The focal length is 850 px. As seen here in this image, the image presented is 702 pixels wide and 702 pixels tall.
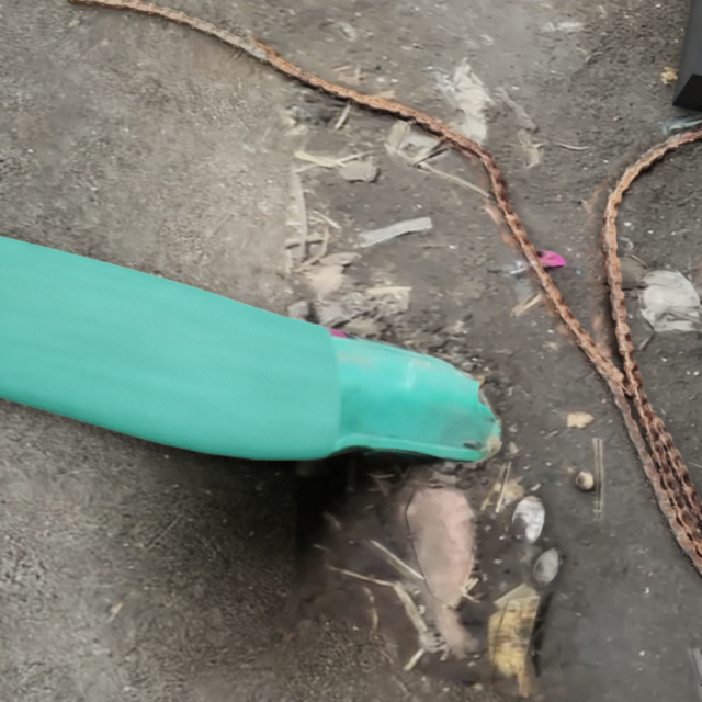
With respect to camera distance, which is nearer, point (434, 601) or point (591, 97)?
point (434, 601)

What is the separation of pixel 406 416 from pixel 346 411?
1.70 inches

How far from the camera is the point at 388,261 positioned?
65.5 centimetres

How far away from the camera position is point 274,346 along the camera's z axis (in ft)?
1.975

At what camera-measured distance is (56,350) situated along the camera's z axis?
0.602m

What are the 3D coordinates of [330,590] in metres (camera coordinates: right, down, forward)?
(-0.014, 0.166, 0.592)

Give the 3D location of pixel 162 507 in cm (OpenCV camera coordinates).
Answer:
(-13.5, 11.2, 61.1)

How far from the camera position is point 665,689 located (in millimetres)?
567

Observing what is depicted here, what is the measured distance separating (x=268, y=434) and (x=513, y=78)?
1.109 feet

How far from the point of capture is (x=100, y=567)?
59.9cm

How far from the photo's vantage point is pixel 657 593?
589 mm

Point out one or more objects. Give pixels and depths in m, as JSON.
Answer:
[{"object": "yellow-tan flat scrap", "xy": [518, 612], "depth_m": 0.581}, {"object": "rusty chain", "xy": [250, 48], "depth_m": 0.687}, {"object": "pale grey strip", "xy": [370, 241], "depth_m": 0.655}, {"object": "grey stone", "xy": [552, 557], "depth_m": 0.585}, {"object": "white scrap", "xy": [658, 296], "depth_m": 0.627}, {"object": "pale scrap", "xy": [470, 86], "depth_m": 0.668}]

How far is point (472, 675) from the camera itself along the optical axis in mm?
574

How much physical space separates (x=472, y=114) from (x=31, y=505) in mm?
441

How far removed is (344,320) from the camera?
0.644 m

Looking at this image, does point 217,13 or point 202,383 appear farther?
point 217,13

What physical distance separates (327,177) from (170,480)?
262 mm

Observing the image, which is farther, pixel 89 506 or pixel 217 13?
pixel 217 13
